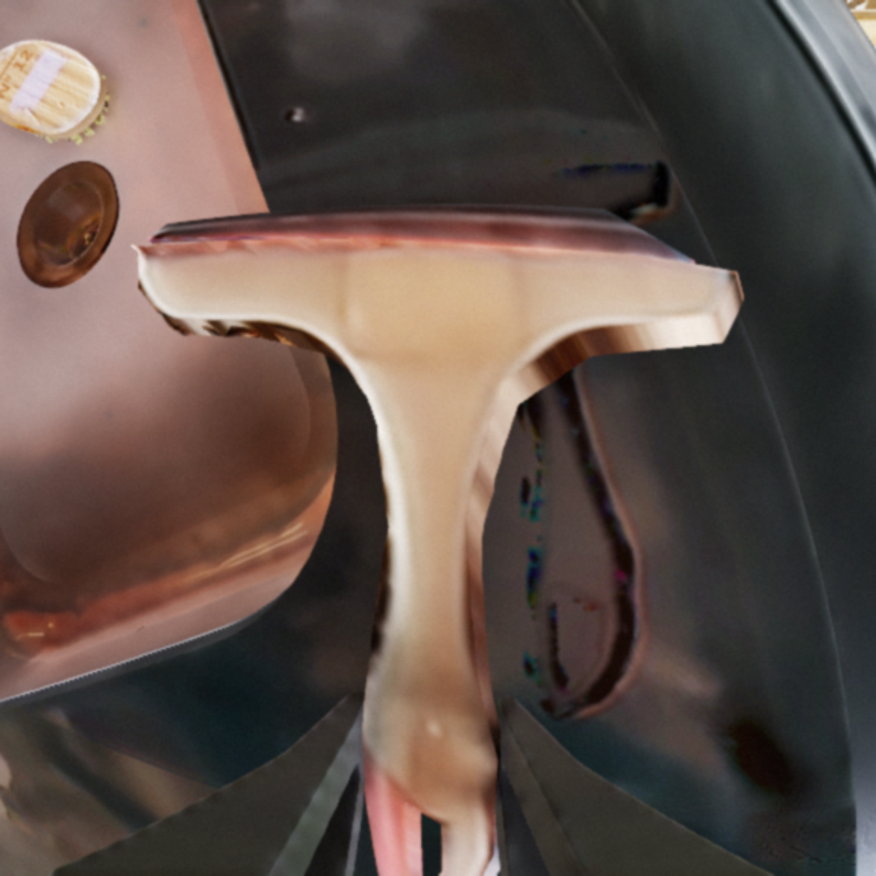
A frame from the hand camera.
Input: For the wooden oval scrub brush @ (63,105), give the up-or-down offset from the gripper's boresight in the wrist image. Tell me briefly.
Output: Estimate: 22.1 centimeters up.
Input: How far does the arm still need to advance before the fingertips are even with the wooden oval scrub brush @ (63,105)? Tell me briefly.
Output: Something like 20.8 centimeters.
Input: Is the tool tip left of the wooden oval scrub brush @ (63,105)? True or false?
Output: false
